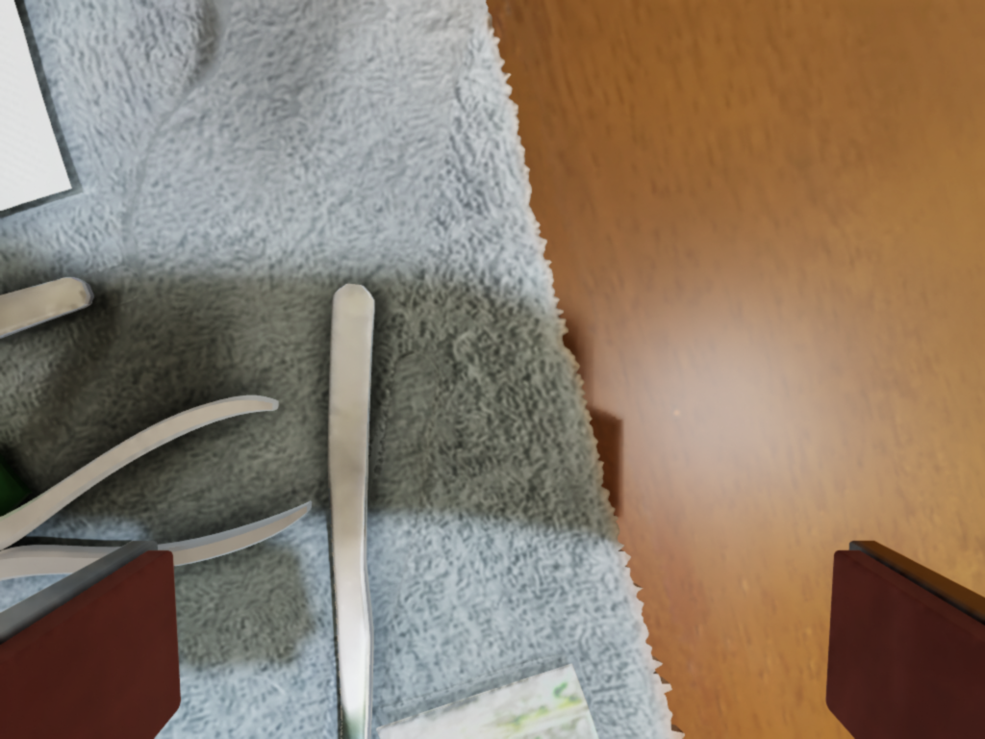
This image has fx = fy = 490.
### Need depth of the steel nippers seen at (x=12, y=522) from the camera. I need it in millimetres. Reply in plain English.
108 millimetres.

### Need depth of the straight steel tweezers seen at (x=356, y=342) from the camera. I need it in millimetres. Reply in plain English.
106 millimetres.

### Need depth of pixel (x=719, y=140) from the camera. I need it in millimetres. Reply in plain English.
116 millimetres.

